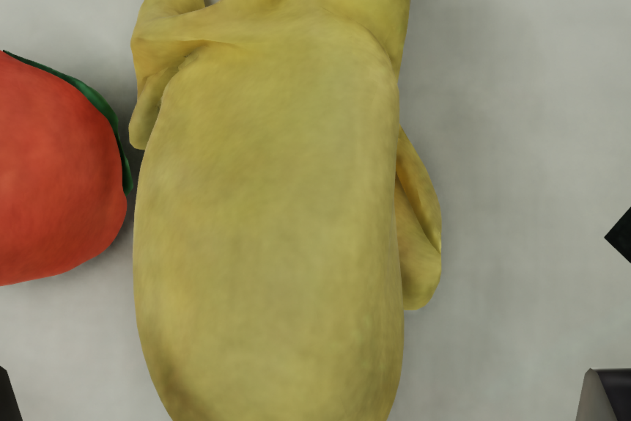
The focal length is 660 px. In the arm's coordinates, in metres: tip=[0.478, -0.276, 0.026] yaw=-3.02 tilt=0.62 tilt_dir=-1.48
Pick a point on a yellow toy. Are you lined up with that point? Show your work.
Yellow toy: at (274, 48)
Going straight down, the gripper lands at: (304, 364)
Gap right in the image ≈ -0.007 m
Gap up in the image ≈ 0.051 m
Image right, in the arm's axes = (cos(yaw), sin(yaw)) = (cos(-3.02), sin(-3.02)) = (-0.993, -0.121)
Image up, in the arm's axes = (-sin(yaw), cos(yaw)) = (0.121, -0.993)
Move = gap right * image right + gap up * image up = -0.007 * (-0.993, -0.121) + 0.051 * (0.121, -0.993) = (0.013, -0.050) m
Goal = tip + move = (0.478, -0.276) + (0.013, -0.050) = (0.491, -0.326) m
Length of the move = sqrt(0.013^2 + (-0.050)^2) = 0.052 m
Lined up (within 0.02 m)? 0.052 >= 0.02, so no
